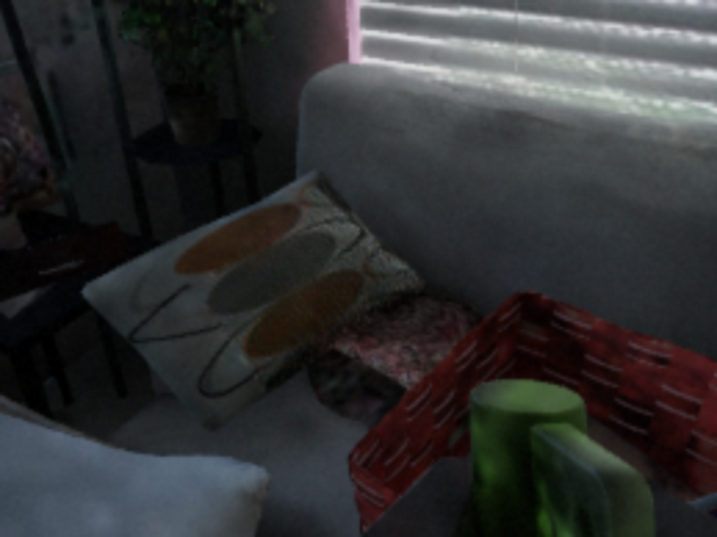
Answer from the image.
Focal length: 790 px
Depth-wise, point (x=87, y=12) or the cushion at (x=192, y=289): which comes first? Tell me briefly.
Looks like the cushion at (x=192, y=289).
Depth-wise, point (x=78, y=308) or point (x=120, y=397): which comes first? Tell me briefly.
Looks like point (x=78, y=308).
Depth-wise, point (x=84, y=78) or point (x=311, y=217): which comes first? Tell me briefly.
Looks like point (x=311, y=217).
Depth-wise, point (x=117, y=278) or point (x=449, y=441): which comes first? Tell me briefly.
Looks like point (x=449, y=441).
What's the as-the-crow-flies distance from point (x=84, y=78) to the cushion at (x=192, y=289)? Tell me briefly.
0.79 m or so.
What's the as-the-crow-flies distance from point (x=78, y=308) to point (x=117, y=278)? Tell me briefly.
Around 0.21 m, point to point.
